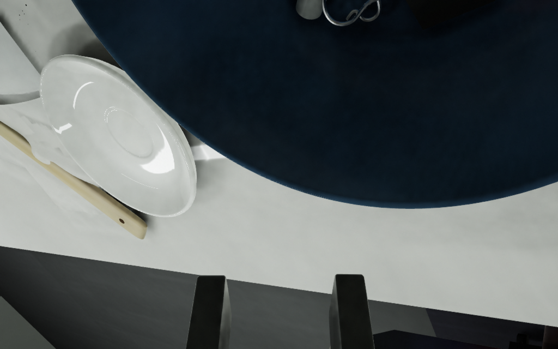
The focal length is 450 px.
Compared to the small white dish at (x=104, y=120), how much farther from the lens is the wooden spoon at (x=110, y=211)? 7 centimetres
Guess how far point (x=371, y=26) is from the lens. 17 centimetres
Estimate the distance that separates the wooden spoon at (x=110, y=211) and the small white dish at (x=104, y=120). 10 centimetres
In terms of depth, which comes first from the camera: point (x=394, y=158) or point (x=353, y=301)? Point (x=353, y=301)
